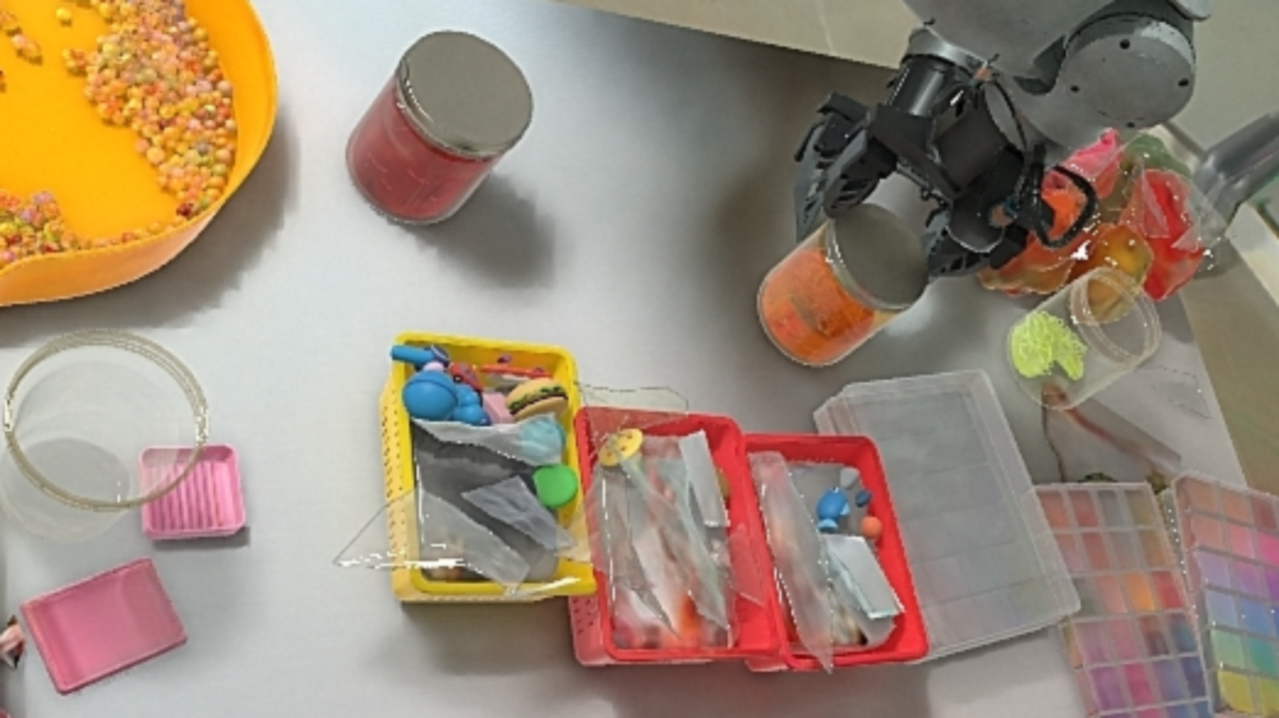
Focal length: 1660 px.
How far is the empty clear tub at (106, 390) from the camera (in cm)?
80.3
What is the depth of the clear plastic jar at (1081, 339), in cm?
131.5
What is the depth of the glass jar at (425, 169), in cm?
101.1
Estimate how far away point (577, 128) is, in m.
1.180
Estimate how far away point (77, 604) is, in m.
0.821
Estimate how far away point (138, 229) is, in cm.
93.3
